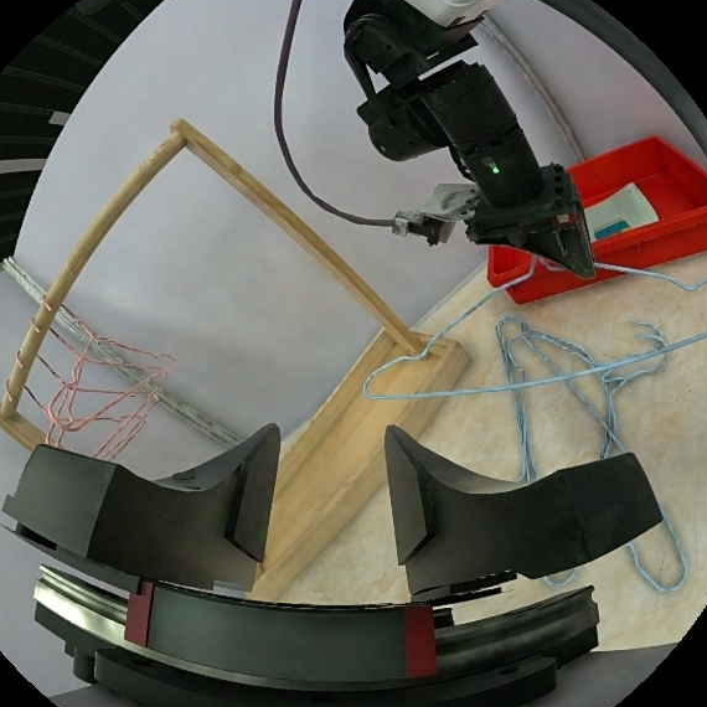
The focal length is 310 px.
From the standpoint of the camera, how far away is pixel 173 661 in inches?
0.67

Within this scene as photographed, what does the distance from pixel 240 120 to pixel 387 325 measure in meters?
0.492

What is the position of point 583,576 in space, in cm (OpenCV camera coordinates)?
(22.3, 20.6, 17.5)

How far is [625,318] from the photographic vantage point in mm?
296

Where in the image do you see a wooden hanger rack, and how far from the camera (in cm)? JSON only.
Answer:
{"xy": [309, 507], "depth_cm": 52.5}

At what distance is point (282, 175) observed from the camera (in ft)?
1.675

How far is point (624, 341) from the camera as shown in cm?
28.4

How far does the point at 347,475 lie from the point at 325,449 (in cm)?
11.3

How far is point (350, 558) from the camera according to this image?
15.36 inches

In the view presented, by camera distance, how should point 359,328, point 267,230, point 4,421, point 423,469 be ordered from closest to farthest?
point 423,469, point 4,421, point 267,230, point 359,328

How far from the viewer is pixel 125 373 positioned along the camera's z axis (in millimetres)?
635

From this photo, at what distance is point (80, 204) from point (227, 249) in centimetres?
40.4

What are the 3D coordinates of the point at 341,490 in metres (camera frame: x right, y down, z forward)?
(-0.016, 0.208, 0.433)

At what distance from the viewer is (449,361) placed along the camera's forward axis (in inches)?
18.08

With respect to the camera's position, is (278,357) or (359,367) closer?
(359,367)

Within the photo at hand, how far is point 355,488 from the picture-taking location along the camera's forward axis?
0.431 meters

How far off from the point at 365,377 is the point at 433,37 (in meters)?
0.603

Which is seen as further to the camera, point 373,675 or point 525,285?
point 525,285
